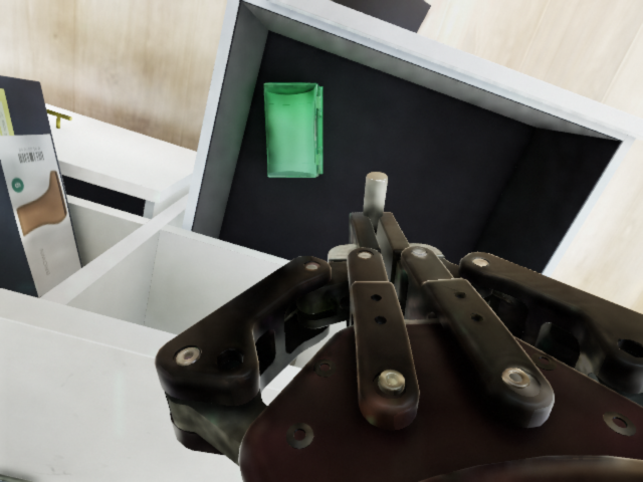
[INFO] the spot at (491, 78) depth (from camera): 404 mm
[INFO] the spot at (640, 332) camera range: 90 mm
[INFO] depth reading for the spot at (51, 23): 723 mm
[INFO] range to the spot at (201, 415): 81 mm
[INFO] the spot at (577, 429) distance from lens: 71 mm
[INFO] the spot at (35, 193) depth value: 382 mm
